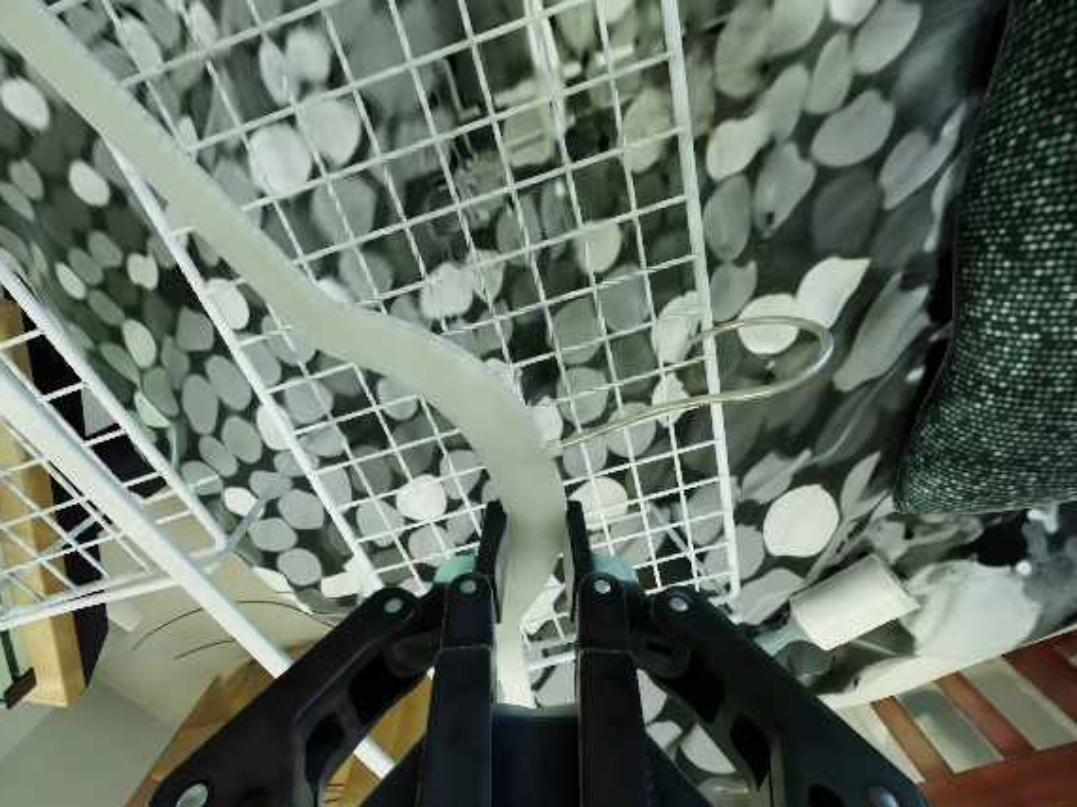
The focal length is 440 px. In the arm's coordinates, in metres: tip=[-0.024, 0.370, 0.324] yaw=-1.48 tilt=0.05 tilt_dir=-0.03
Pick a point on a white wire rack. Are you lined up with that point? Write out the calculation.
White wire rack: at (694, 201)
Going straight down, the gripper lands at: (531, 350)
Gap right in the picture: about 0.078 m
Gap up in the picture: about 0.108 m
Picture right, in the arm's axes = (cos(yaw), sin(yaw)) = (cos(-1.48), sin(-1.48)) = (0.091, -0.996)
Picture up, in the arm's axes = (-sin(yaw), cos(yaw)) = (0.996, 0.091)
Move = gap right * picture right + gap up * picture up = 0.078 * (0.091, -0.996) + 0.108 * (0.996, 0.091) = (0.115, -0.068) m
Target = tip + move = (-0.024, 0.370) + (0.115, -0.068) = (0.091, 0.302) m
Distance to move = sqrt(0.115^2 + (-0.068)^2) = 0.134 m
Lined up (within 0.02 m)? 0.134 >= 0.02, so no
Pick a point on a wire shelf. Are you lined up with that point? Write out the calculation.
Wire shelf: at (118, 594)
Going straight down, the gripper lands at: (531, 350)
Gap right in the picture: about -0.246 m
Gap up in the picture: about -0.096 m
Picture right, in the arm's axes = (cos(yaw), sin(yaw)) = (cos(-1.48), sin(-1.48)) = (0.091, -0.996)
Picture up, in the arm's axes = (-sin(yaw), cos(yaw)) = (0.996, 0.091)
Move = gap right * picture right + gap up * picture up = -0.246 * (0.091, -0.996) + (-0.096) * (0.996, 0.091) = (-0.118, 0.236) m
Target = tip + move = (-0.024, 0.370) + (-0.118, 0.236) = (-0.142, 0.606) m
Distance to move = sqrt((-0.118)^2 + 0.236^2) = 0.264 m
Lined up (within 0.02 m)? 0.264 >= 0.02, so no
